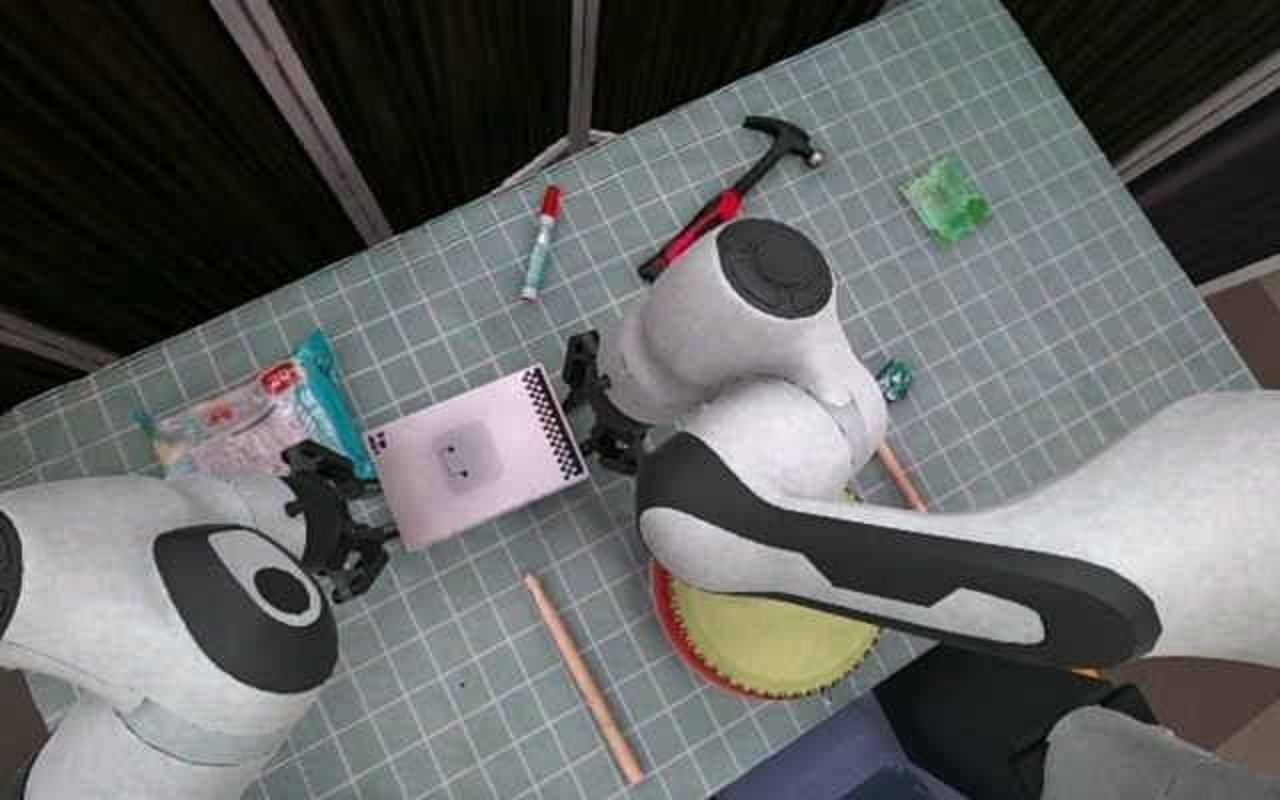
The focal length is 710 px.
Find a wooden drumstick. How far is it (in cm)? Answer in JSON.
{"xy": [559, 635], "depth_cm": 72.3}
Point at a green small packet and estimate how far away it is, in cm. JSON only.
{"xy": [947, 207], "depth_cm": 87.9}
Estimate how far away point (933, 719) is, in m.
0.948
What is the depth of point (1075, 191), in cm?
91.3
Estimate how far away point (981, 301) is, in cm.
86.8
